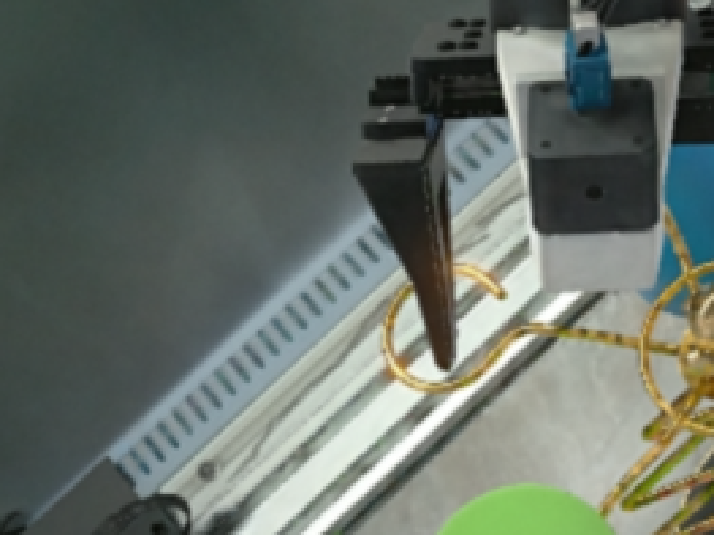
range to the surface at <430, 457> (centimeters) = 103.9
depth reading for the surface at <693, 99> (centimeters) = 52.8
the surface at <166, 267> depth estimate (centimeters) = 112.5
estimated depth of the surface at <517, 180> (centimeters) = 106.1
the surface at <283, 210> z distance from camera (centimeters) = 111.0
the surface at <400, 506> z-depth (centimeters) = 101.6
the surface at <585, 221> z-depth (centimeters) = 46.6
